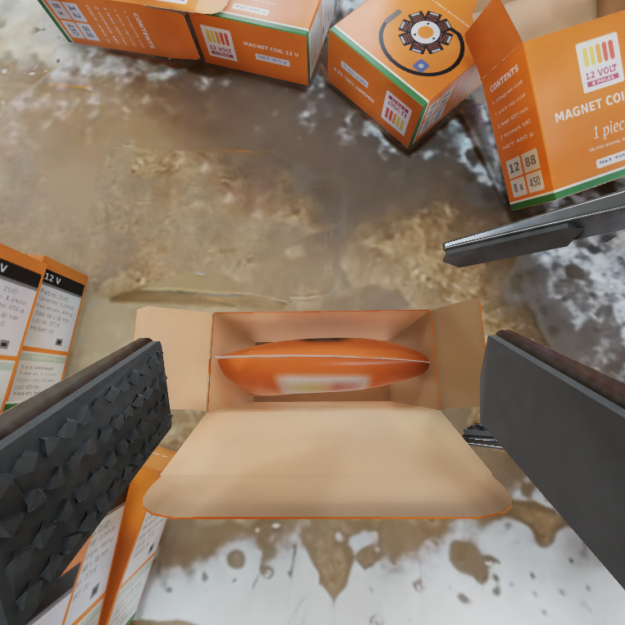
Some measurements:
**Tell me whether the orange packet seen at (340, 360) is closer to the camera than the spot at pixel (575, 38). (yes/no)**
yes

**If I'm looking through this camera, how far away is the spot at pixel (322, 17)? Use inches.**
Depth: 11.8 inches.

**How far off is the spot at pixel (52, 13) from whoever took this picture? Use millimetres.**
I'd estimate 308 millimetres.

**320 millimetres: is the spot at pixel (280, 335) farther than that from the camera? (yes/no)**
no

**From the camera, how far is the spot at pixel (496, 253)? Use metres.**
Maybe 0.165 metres.

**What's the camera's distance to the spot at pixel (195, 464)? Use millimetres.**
Looks like 112 millimetres.

